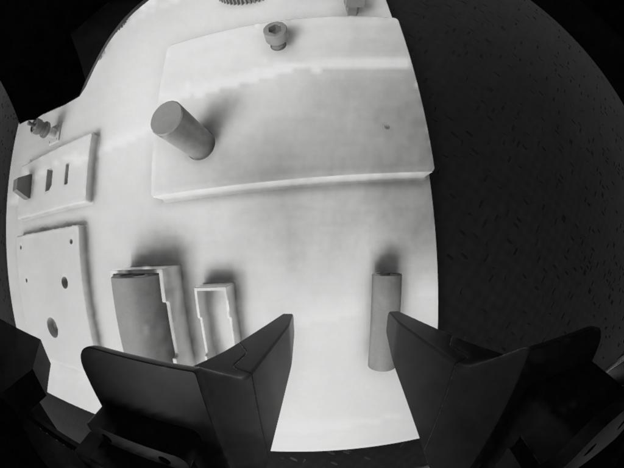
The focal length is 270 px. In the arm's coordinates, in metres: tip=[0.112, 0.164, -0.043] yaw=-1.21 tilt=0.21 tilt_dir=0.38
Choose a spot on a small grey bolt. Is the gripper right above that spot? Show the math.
Small grey bolt: at (273, 34)
Spot straight below the gripper: (336, 307)
Offset right in the image ≈ -0.031 m
Offset up in the image ≈ 0.141 m
Image right, in the arm's axes = (cos(yaw), sin(yaw)) = (cos(-1.21), sin(-1.21)) = (0.353, -0.936)
Image up, in the arm's axes = (-sin(yaw), cos(yaw)) = (0.936, 0.353)
Move = offset right × image right + offset up × image up = -0.031 × (0.353, -0.936) + 0.141 × (0.936, 0.353) = (0.121, 0.079) m
Goal = tip + move = (0.112, 0.164) + (0.121, 0.079) = (0.233, 0.243) m
Distance to move = √(0.121² + 0.079²) = 0.145 m
Lined up (within 0.02 m)? 0.145 ≥ 0.02, so no
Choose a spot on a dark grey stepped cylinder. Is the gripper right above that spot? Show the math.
Dark grey stepped cylinder: at (39, 126)
Spot straight below the gripper: (336, 307)
Offset right in the image ≈ -0.229 m
Offset up in the image ≈ 0.125 m
Image right, in the arm's axes = (cos(yaw), sin(yaw)) = (cos(-1.21), sin(-1.21)) = (0.353, -0.936)
Image up, in the arm's axes = (-sin(yaw), cos(yaw)) = (0.936, 0.353)
Move = offset right × image right + offset up × image up = -0.229 × (0.353, -0.936) + 0.125 × (0.936, 0.353) = (0.036, 0.258) m
Goal = tip + move = (0.112, 0.164) + (0.036, 0.258) = (0.148, 0.422) m
Distance to move = √(0.036² + 0.258²) = 0.260 m
Lined up (within 0.02 m)? 0.260 ≥ 0.02, so no
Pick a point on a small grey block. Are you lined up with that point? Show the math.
Small grey block: at (21, 188)
Spot straight below the gripper: (336, 307)
Offset right in the image ≈ -0.252 m
Offset up in the image ≈ 0.077 m
Image right, in the arm's axes = (cos(yaw), sin(yaw)) = (cos(-1.21), sin(-1.21)) = (0.353, -0.936)
Image up, in the arm's axes = (-sin(yaw), cos(yaw)) = (0.936, 0.353)
Move = offset right × image right + offset up × image up = -0.252 × (0.353, -0.936) + 0.077 × (0.936, 0.353) = (-0.017, 0.263) m
Goal = tip + move = (0.112, 0.164) + (-0.017, 0.263) = (0.095, 0.427) m
Distance to move = √((-0.017)² + 0.263²) = 0.264 m
Lined up (within 0.02 m)? 0.264 ≥ 0.02, so no
